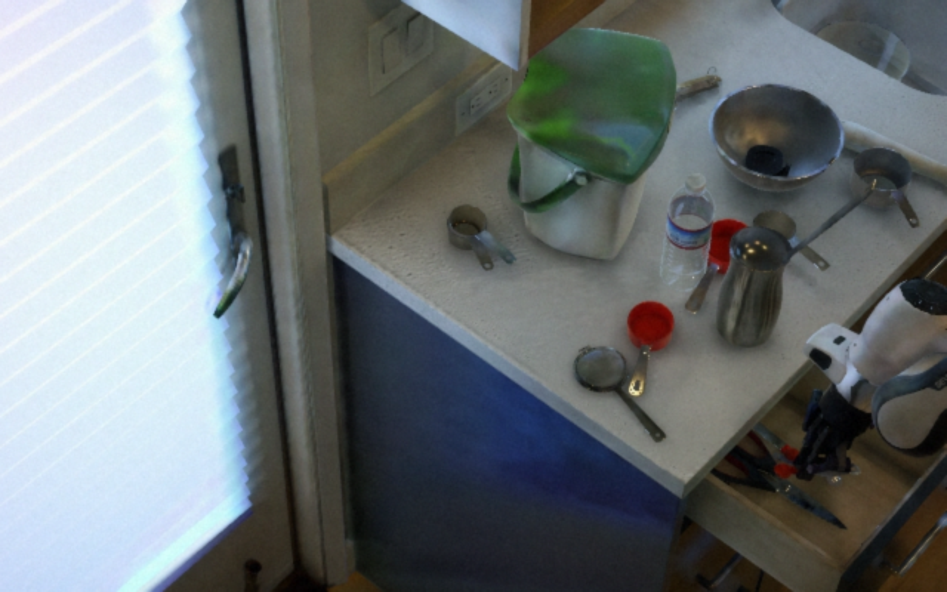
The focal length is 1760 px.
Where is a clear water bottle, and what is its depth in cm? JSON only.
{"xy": [688, 247], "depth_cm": 235.8}
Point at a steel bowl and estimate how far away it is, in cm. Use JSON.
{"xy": [765, 117], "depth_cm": 262.6}
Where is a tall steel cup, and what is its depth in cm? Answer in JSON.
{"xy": [749, 298], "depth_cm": 229.8}
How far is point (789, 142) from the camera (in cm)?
262.0
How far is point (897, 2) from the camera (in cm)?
303.6
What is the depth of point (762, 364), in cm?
235.7
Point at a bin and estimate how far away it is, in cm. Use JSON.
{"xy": [589, 91], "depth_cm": 235.0}
